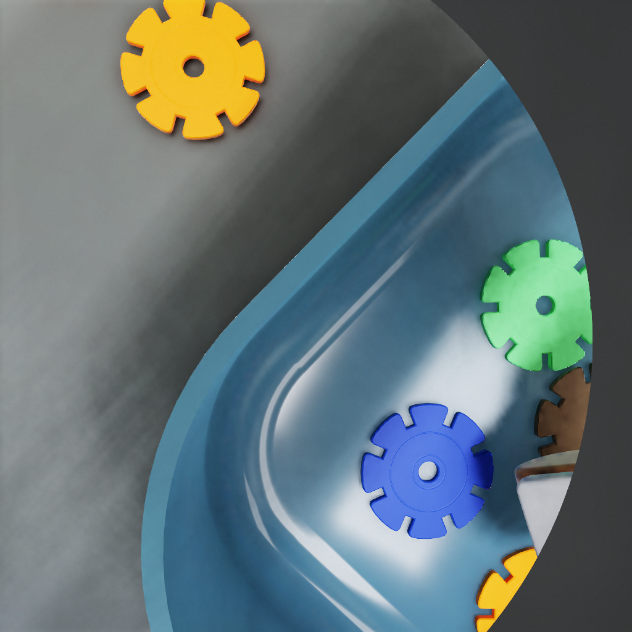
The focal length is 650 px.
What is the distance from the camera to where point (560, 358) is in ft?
0.519

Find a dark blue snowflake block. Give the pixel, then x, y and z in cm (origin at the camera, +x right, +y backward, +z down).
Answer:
[413,500], at (2.3, -15.4, 4.4)

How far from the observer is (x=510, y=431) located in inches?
6.28

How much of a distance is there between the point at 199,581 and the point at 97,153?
94 mm

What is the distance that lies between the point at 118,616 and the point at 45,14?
137mm

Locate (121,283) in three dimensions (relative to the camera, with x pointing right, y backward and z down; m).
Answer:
(-0.044, -0.149, -0.007)

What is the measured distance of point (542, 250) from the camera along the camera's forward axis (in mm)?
160

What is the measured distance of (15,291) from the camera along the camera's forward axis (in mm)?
147

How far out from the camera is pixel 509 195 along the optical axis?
0.519ft

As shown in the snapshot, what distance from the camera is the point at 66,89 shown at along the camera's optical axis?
147mm

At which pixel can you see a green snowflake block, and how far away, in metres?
[548, 272], 0.157 metres

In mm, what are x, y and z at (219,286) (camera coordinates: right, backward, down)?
(-22, -152, -7)

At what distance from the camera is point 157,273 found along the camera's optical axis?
15.0 centimetres

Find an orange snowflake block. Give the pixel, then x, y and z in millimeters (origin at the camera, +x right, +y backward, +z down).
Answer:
[226, 89], at (-20, -149, -51)

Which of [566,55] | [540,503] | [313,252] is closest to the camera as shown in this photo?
[566,55]

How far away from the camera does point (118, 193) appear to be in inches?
5.86

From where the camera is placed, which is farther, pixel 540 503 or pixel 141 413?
pixel 141 413

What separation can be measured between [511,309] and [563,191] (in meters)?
0.032

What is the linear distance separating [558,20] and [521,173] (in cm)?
15.1

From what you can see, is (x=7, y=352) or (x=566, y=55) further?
(x=7, y=352)
